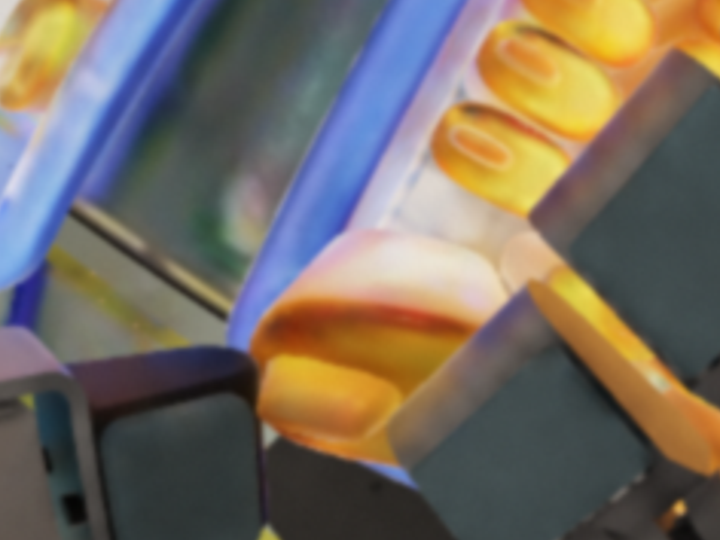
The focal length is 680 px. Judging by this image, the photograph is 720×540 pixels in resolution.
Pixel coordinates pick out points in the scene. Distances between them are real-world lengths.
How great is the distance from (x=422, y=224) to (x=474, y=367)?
18.3 cm

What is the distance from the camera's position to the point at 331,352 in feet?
0.292

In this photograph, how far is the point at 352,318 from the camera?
0.090 m

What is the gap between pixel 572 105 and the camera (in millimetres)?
168

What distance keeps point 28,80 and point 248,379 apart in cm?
14.9

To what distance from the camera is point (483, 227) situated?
251 mm

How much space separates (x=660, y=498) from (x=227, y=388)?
0.164ft

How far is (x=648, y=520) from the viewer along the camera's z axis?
0.067 metres

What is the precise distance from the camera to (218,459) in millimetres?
75

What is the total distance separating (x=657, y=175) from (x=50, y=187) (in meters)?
0.170

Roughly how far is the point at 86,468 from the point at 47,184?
0.451ft

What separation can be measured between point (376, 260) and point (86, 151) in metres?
0.107

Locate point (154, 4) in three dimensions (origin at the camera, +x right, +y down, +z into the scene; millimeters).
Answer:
(-56, -71, 169)

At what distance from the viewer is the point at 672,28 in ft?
0.597

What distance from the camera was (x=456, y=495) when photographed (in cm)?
6.9

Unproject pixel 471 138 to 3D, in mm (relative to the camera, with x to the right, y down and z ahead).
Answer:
(27, -32, 161)

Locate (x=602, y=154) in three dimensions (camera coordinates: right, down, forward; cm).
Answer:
(2.4, -1.2, 6.5)

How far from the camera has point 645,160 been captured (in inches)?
2.35
